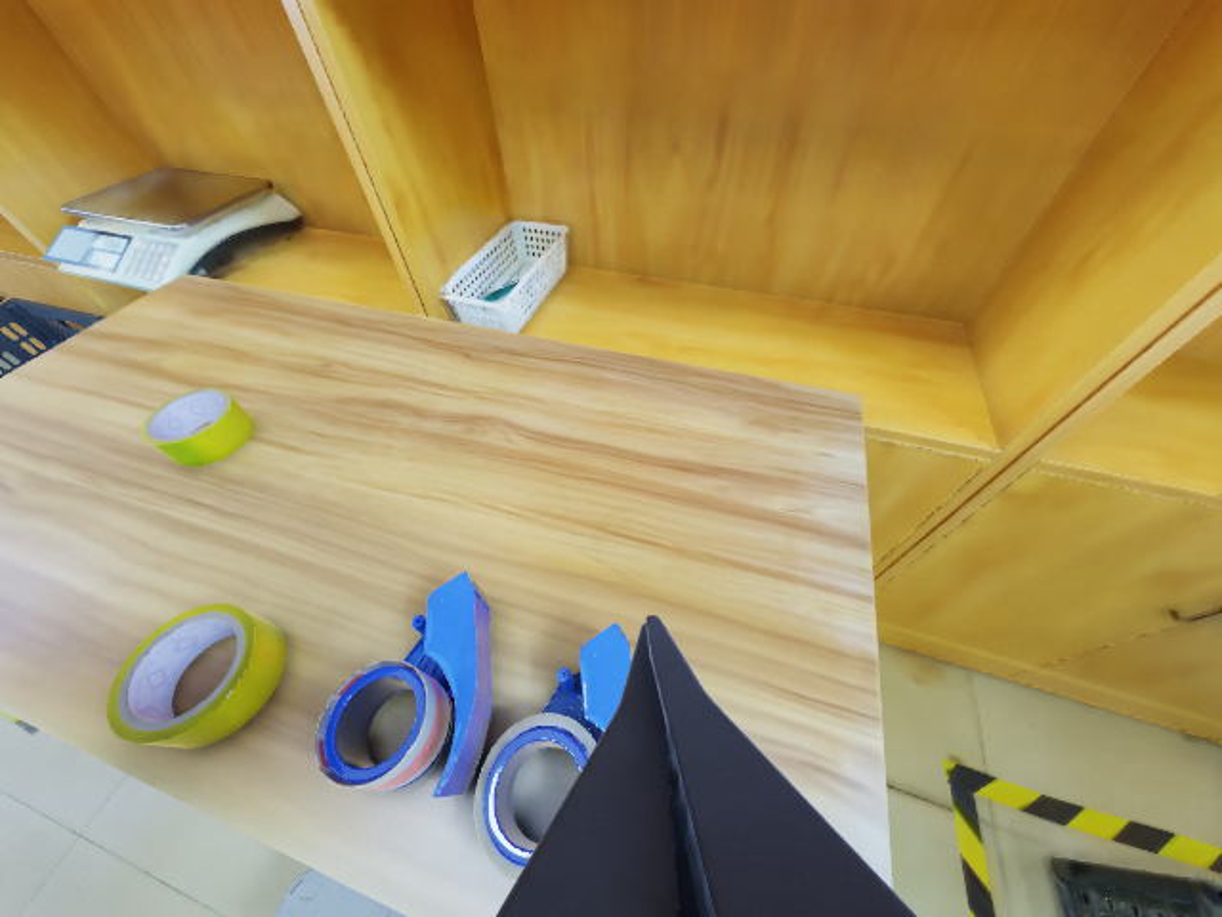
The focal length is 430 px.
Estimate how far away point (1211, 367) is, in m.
0.645
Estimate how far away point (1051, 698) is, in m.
0.997
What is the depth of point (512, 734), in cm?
30.6
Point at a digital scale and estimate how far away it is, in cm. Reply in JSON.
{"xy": [165, 235], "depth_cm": 83.3}
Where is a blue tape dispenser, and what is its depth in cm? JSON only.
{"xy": [464, 635], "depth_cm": 32.9}
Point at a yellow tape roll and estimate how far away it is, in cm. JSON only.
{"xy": [237, 428], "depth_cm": 52.8}
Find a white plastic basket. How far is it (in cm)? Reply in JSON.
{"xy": [510, 318], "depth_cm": 69.8}
